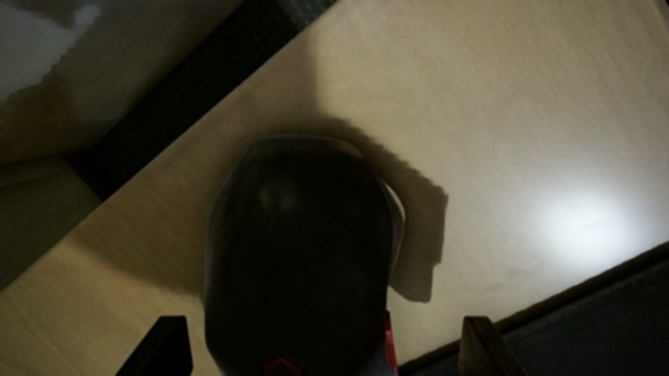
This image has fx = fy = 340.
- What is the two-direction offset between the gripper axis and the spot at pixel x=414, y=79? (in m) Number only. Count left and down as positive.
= (-0.028, -0.079)
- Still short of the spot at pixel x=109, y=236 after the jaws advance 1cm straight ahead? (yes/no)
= yes
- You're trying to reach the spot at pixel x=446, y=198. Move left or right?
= right
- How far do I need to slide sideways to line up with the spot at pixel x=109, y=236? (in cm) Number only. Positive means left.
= +9.0
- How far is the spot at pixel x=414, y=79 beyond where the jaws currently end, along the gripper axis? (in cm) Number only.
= 1.0
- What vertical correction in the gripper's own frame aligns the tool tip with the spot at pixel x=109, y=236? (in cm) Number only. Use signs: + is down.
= -1.7
